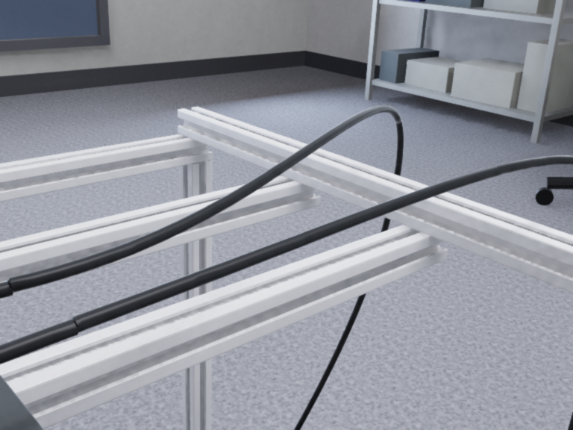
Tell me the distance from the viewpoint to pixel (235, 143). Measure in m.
Around 0.497 m.
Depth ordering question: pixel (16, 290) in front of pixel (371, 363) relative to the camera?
Yep.
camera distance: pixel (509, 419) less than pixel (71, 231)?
Nope.
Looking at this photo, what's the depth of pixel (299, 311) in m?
About 0.317 m from the camera.
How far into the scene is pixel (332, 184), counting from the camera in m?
About 0.427 m.
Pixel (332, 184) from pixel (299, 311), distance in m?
They're about 0.130 m apart.
